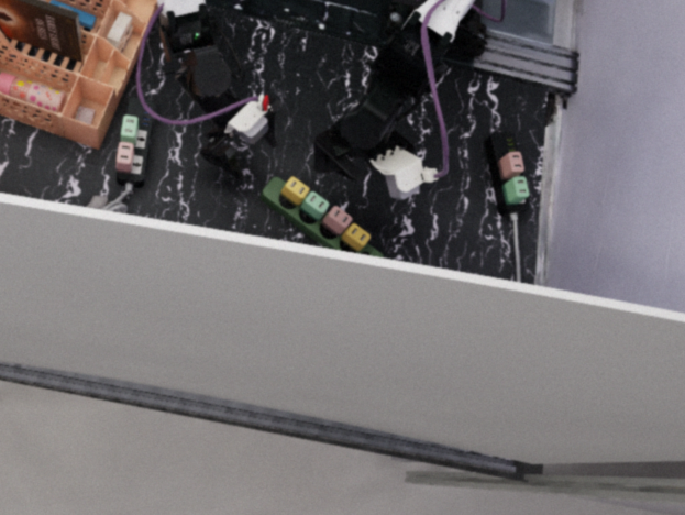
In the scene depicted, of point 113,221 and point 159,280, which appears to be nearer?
point 113,221

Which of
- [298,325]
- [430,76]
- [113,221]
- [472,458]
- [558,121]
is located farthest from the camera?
[558,121]

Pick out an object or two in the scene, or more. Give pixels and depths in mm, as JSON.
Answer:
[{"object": "black socket strip", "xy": [493, 148], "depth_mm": 1510}]

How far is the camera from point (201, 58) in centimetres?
111.9

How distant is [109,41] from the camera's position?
4.440 ft

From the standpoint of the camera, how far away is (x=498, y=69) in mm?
1598

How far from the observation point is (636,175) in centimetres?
134.1

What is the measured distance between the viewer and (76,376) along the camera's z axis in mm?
1265

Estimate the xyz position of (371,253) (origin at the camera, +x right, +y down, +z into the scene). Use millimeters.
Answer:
(49, -7, 1395)

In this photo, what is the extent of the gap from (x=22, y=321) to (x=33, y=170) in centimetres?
68.6

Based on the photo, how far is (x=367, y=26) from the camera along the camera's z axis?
5.087ft

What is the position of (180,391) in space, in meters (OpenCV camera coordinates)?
(-0.275, 0.228, 1.303)

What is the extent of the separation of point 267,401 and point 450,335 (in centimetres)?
68.3

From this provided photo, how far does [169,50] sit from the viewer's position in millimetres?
1171

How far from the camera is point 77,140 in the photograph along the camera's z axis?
133.3 centimetres

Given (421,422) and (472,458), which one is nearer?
(421,422)

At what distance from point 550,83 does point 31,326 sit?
122.1 centimetres

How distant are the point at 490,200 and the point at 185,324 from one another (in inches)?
39.06
